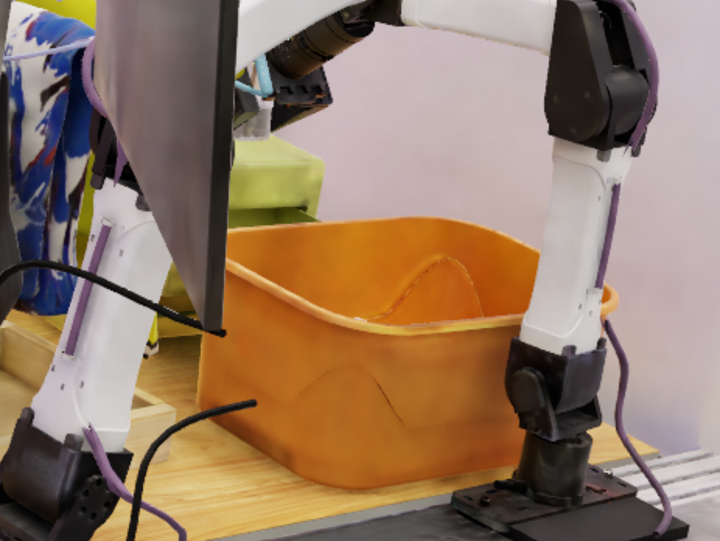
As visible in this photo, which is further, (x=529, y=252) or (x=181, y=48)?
(x=529, y=252)

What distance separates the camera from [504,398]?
2.313 metres

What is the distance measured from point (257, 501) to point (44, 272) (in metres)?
0.297

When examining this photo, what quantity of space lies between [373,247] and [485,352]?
0.272 meters

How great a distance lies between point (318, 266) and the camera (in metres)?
2.453

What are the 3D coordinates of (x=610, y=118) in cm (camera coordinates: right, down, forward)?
(21.9, -13.3, 214.1)

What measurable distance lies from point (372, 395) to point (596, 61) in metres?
0.360

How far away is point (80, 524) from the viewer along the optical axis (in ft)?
5.891

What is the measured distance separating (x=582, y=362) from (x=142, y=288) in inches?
22.57

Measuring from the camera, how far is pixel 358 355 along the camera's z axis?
2.181m

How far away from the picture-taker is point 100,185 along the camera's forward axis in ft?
5.836

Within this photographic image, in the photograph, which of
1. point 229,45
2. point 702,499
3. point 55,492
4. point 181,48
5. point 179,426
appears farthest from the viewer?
point 702,499

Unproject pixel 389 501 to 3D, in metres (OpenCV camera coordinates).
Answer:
(0.027, 0.211, 2.235)

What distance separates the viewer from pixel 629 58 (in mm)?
2198

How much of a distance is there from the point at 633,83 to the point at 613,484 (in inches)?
15.65

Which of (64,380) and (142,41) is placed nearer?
(142,41)

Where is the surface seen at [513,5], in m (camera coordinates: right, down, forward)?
(0.138, -0.238, 2.198)

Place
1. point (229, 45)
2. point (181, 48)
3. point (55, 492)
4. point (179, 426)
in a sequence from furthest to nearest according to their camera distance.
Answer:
point (55, 492) → point (179, 426) → point (181, 48) → point (229, 45)

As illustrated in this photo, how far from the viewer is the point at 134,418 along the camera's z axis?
2.170 metres

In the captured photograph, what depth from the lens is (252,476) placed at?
2230mm

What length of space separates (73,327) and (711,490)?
0.876m

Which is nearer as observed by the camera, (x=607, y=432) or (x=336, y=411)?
(x=336, y=411)

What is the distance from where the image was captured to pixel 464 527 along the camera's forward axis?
2.201 meters
